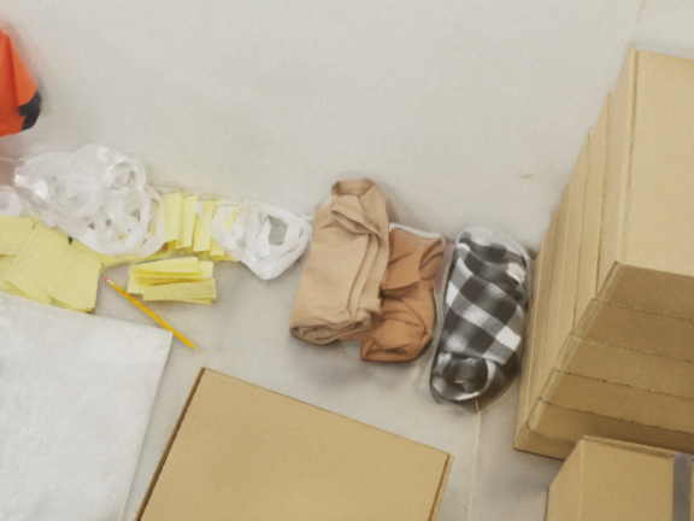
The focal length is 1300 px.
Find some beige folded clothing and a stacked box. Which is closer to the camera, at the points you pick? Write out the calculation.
Beige folded clothing: pixel (339, 300), depth ≈ 188.8 cm
Stacked box: pixel (587, 317), depth ≈ 153.8 cm
Compare the depths: 153.8 < 188.8
Answer: stacked box
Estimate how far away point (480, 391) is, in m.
1.874
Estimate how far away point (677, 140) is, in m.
1.528
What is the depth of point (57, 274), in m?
1.976
